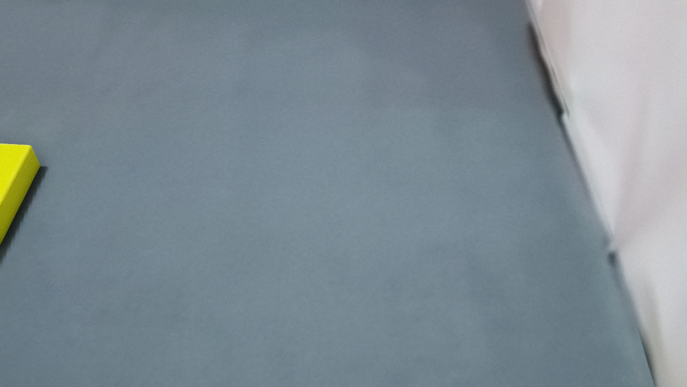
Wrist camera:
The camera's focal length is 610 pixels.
is the spot at pixel [2, 189] further away than 47 cm from cam
Answer yes or no.
No
is the spot at pixel [11, 191] further away than 52 cm from cam
Answer yes or no.
No
is the spot at pixel [17, 209] further away than 14 cm from cam
Answer yes or no.
Yes
is the spot at pixel [21, 190] further away than 20 cm from cam
Answer yes or no.
Yes
is the spot at pixel [15, 177] further away than 70 cm from cam
Answer yes or no.
No
is the spot at pixel [8, 179] further away than 40 cm from cam
Answer yes or no.
No
How far from the camera would you say the spot at pixel [14, 177] is?
Around 28.5 cm
How much is the distance from the spot at pixel [17, 209] to the spot at pixel [2, 189]?
Around 1.4 cm
